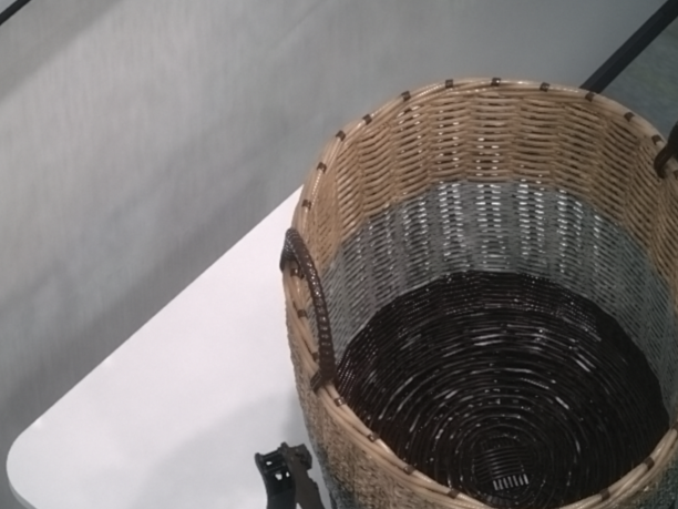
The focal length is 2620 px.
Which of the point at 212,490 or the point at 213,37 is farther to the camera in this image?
the point at 213,37

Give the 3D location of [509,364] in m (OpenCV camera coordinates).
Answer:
(0.153, 0.099, 2.369)

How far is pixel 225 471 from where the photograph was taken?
2.30 metres

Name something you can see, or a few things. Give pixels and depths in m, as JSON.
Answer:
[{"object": "clothes basket", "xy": [521, 312], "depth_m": 2.379}]

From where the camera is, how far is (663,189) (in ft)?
7.00

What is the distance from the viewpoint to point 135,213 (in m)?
2.50

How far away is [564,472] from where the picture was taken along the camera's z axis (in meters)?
2.27

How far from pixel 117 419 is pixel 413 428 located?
0.26 meters

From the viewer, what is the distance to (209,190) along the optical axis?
260.4cm

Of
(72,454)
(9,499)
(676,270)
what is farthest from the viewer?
(9,499)

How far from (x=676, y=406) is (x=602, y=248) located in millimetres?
164

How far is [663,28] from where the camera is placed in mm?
3384

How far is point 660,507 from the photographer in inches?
83.56

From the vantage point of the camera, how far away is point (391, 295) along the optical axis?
7.624ft

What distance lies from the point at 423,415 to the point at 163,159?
375 millimetres

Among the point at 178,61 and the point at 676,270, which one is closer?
the point at 676,270

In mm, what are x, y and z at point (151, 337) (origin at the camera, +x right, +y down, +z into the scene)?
(-171, 76, 2389)

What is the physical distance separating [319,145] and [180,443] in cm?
53.3
